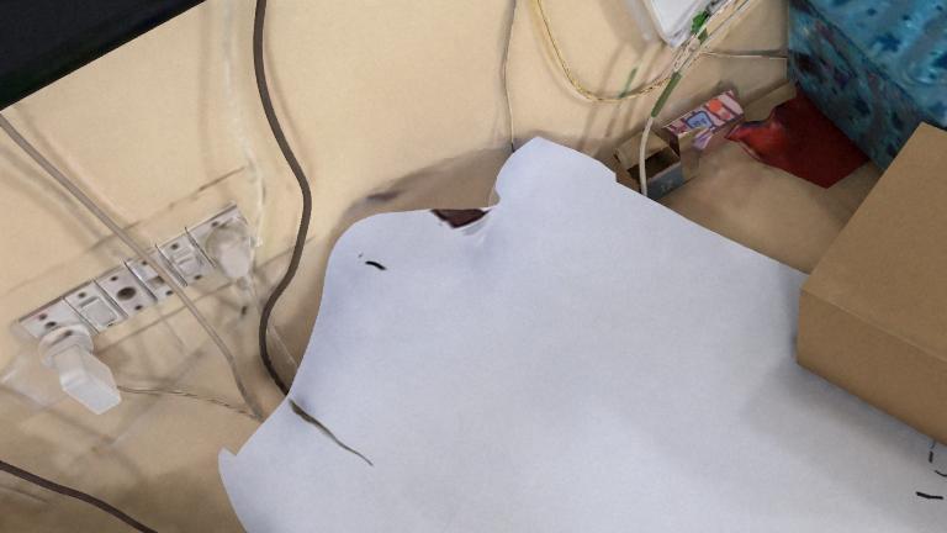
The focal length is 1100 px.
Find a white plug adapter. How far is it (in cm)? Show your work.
Location: (83, 386)
Edges: (54, 329), (103, 412)
Size in the image = √((103 - 54)² + (412 - 329)²) = 96 px
Physical size ≈ 8.0 cm
Distance from the camera = focal length × physical size / size in the image = 1100 × 8.0 / 96 = 91.7 cm
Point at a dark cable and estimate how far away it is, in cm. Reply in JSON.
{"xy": [257, 24], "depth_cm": 73.8}
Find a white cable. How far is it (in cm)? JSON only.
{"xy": [689, 58], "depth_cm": 95.0}
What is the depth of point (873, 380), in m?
0.881
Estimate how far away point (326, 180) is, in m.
0.922
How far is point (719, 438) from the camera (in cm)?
91.3
